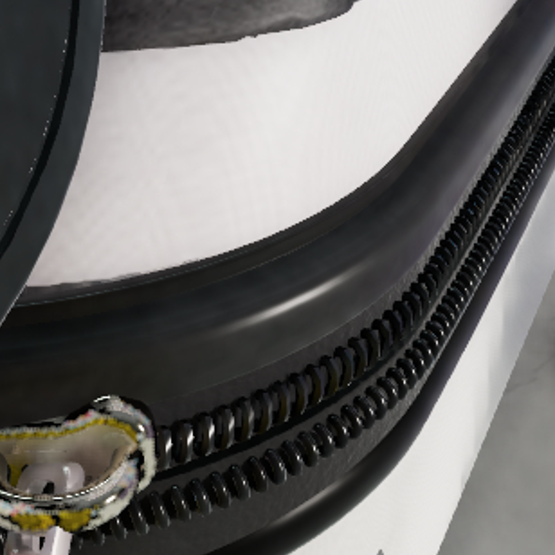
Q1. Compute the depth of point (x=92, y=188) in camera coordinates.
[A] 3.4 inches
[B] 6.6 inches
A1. A

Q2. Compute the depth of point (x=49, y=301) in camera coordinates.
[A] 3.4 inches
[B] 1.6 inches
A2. A

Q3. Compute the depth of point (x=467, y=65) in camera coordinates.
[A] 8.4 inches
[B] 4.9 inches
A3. B

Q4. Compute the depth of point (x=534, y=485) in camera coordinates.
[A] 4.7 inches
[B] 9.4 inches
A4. B

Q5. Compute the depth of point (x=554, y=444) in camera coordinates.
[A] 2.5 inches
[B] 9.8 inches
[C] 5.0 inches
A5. B

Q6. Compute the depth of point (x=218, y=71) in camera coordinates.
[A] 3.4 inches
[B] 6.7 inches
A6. A

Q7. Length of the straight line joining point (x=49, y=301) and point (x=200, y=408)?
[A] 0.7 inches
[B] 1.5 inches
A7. A

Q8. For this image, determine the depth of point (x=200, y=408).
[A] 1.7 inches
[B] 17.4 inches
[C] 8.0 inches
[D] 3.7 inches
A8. D

